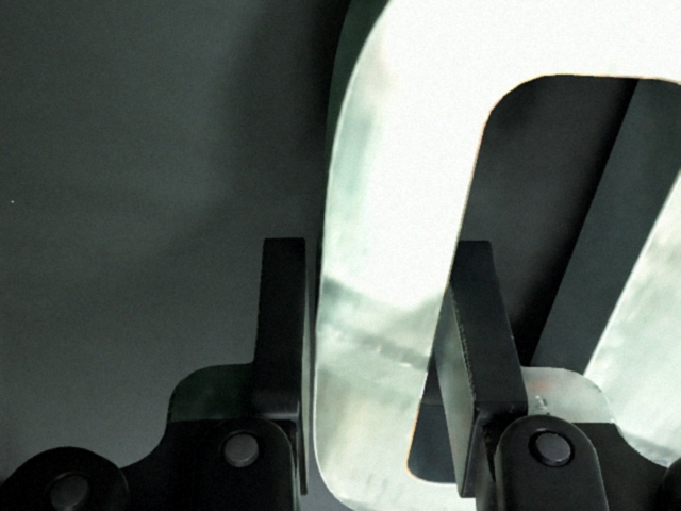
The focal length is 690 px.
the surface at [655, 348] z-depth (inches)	5
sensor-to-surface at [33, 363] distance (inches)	7
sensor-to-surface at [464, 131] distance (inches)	4
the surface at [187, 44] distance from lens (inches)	5
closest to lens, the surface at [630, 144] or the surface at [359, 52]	surface at [359, 52]
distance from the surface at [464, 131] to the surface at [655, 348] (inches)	2
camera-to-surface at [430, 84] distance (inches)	3
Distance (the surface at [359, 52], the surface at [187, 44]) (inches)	2
